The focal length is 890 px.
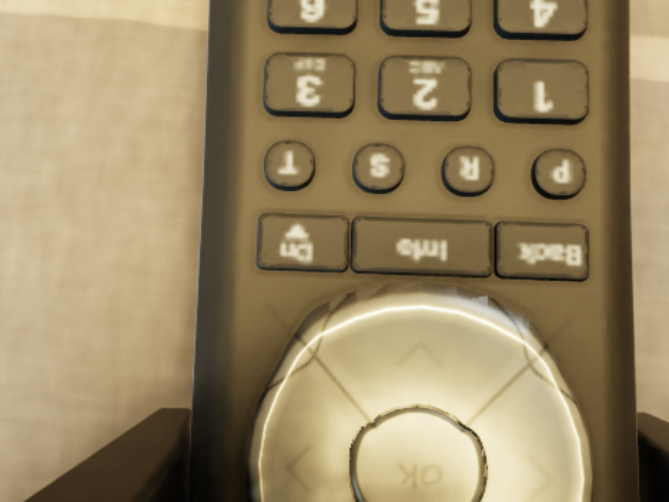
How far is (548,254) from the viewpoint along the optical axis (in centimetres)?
9.5

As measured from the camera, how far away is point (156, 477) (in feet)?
0.272

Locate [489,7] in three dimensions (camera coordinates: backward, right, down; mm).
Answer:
(-101, 17, -27)

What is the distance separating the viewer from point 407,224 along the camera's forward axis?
3.73 inches

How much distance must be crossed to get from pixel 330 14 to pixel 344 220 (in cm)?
2.3

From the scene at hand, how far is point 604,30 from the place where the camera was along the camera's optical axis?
10.1 centimetres

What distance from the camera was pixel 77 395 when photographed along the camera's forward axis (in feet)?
0.355

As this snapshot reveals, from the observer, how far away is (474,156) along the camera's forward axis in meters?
0.096

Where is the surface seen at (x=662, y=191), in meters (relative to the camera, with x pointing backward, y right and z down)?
(-0.129, 0.046, -0.008)

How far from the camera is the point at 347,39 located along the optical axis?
0.327ft

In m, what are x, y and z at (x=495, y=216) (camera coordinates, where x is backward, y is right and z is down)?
(-0.096, 0.017, -0.004)

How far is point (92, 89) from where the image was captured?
0.118 m

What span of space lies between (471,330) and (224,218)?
29mm

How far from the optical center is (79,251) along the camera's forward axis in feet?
0.369

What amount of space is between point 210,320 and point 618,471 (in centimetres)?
4.5
